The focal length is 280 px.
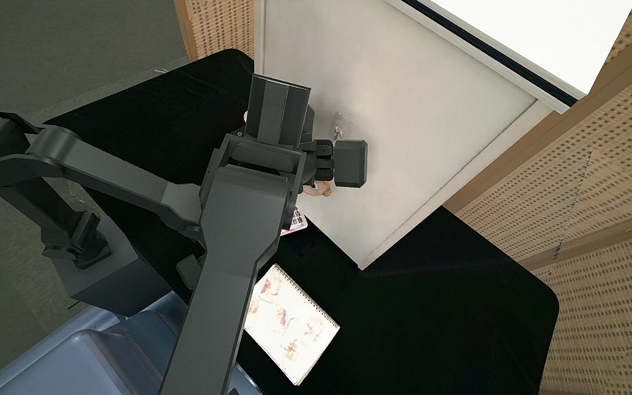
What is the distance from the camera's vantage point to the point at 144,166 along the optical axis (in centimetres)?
75.9

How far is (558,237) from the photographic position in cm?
101.4

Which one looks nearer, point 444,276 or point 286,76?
point 286,76

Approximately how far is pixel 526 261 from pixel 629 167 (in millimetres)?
551

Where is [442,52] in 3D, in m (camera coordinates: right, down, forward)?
(0.125, -0.143, 0.273)

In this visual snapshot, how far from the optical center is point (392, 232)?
0.497 meters

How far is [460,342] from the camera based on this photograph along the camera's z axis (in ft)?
2.231

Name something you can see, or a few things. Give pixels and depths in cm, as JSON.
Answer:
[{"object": "adhesive hook", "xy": [342, 131], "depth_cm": 43.4}, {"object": "white spiral notebook", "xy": [279, 332], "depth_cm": 61.0}]

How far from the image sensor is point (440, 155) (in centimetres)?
34.1

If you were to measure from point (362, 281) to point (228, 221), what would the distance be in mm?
571

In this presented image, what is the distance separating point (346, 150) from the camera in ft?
1.156

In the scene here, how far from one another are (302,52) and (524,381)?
0.871 meters

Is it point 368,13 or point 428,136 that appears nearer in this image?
point 368,13

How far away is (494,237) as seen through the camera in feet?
3.813

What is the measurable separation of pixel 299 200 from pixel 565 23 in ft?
1.728

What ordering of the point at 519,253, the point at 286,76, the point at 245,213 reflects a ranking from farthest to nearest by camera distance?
the point at 519,253
the point at 286,76
the point at 245,213

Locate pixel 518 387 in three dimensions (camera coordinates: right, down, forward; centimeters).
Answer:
(47.5, 44.7, 65.2)

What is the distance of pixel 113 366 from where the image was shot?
1.713 ft
